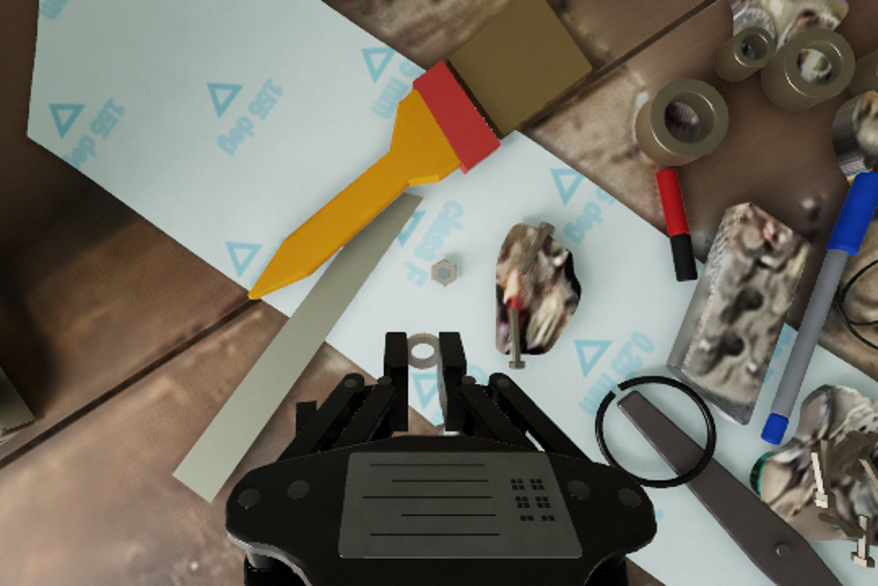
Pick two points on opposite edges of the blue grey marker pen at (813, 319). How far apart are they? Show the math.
Physical span ≈ 13.8 cm
Opposite edges: (764, 440), (874, 171)
Span in the image = sqrt((874 - 764)^2 + (440 - 171)^2) = 291 px
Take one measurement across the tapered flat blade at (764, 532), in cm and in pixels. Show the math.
Physical span ≈ 2.5 cm
Opposite edges: (744, 554), (780, 516)
Span in the image = sqrt((780 - 744)^2 + (554 - 516)^2) = 52 px
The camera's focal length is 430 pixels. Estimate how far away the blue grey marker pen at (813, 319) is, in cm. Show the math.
Distance = focal length * physical span / span in the image = 430 * 13.8 / 291 = 20.4 cm
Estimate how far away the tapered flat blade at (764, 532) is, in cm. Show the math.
Distance = focal length * physical span / span in the image = 430 * 2.5 / 52 = 20.7 cm
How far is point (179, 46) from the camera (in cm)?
21.9
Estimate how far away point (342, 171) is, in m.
0.22
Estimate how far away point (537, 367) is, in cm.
21.6
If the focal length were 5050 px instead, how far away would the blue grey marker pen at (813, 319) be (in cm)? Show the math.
Distance = focal length * physical span / span in the image = 5050 * 13.8 / 291 = 239.5 cm
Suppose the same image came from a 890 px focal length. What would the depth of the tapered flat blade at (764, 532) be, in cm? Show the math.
Distance = focal length * physical span / span in the image = 890 * 2.5 / 52 = 42.8 cm
